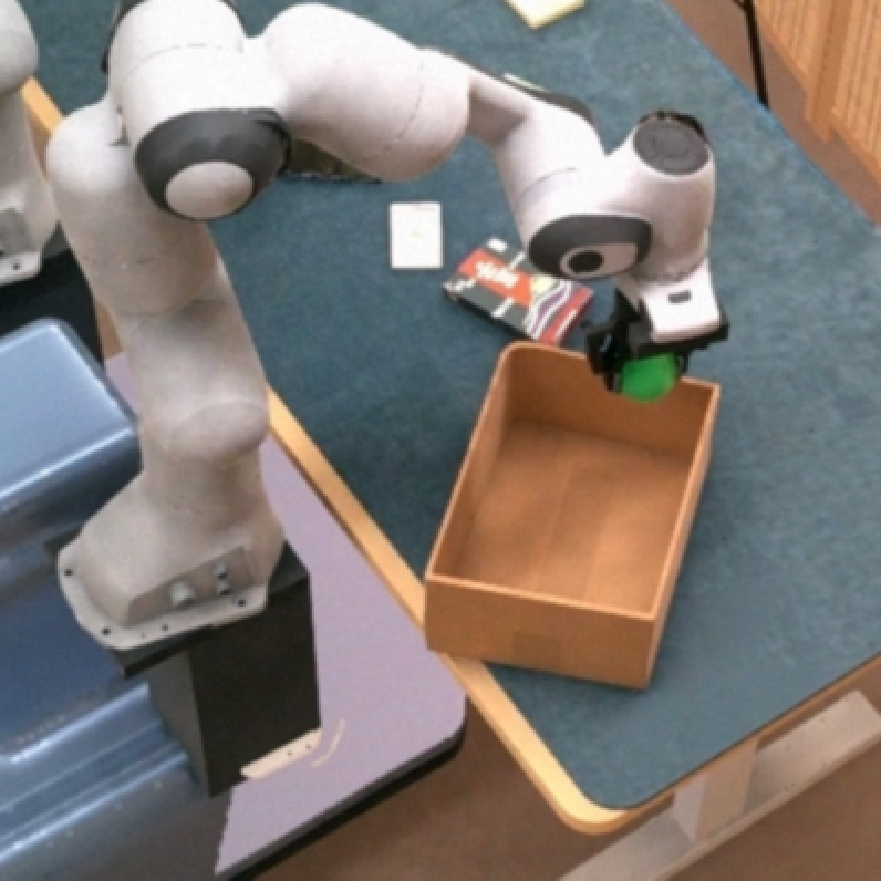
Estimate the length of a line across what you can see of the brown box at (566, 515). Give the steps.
Real size: about 23.5 cm
Edges: (456, 485), (686, 548)
Apparent size = sqrt((686 - 456)^2 + (548 - 485)^2) = 238 px
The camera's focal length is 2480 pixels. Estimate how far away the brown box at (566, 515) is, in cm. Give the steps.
Distance from the camera = focal length * real size / apparent size = 2480 * 23.5 / 238 = 244.9 cm
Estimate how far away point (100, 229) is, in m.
2.000
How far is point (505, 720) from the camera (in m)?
2.437
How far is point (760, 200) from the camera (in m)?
2.850
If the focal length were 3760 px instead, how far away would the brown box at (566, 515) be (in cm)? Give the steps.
Distance from the camera = focal length * real size / apparent size = 3760 * 23.5 / 238 = 371.3 cm
